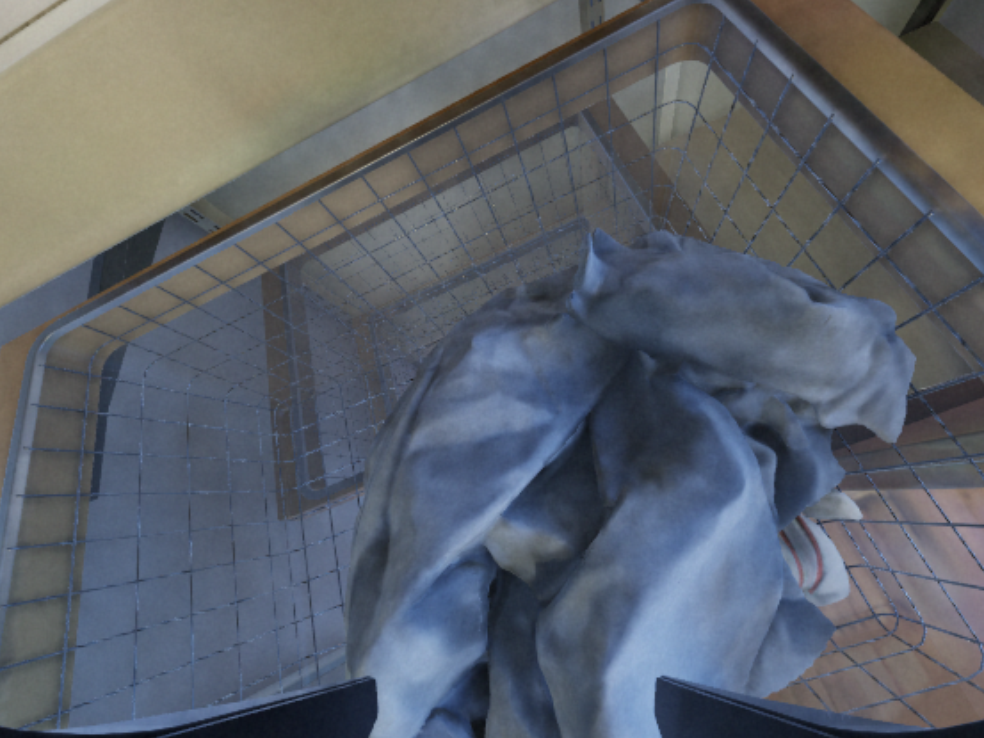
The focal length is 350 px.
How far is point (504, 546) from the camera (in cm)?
17.0
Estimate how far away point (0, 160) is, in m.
0.081
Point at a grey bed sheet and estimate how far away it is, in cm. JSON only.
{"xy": [500, 561], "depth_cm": 17.7}
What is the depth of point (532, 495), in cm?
18.4
